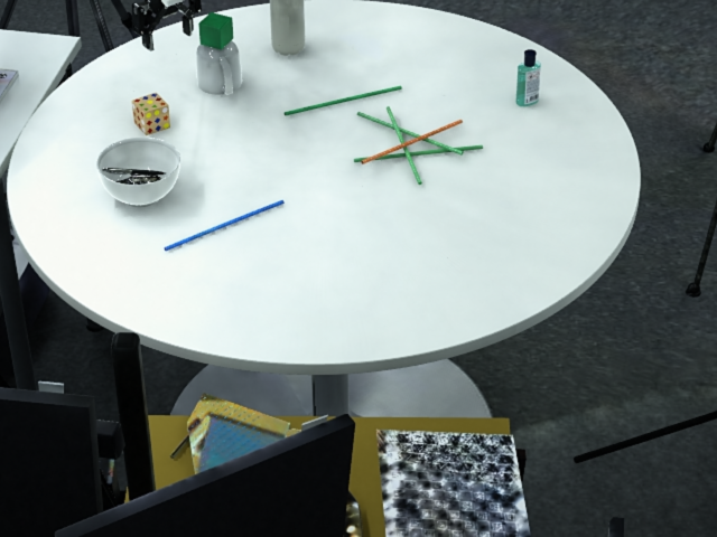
Where along the depth axis is the white mug at (210, 71), counting from the camera, in m? Just the number. Answer: 3.53
Find the distance between the point at (318, 3) and the camera. (Unit: m) Just the number. Answer: 3.84
Please identify which of the green block at (217, 36) and the point at (391, 351) is nearest the camera. Answer: point at (391, 351)
Which is closest to the camera between the point at (682, 371) and the point at (375, 357)? Answer: point at (375, 357)
Who's closer to the camera, the point at (285, 126) or the point at (698, 87)? Answer: point at (285, 126)
How far away does the point at (235, 421) sit from the point where this was shot, in m? Just the number. Answer: 2.80
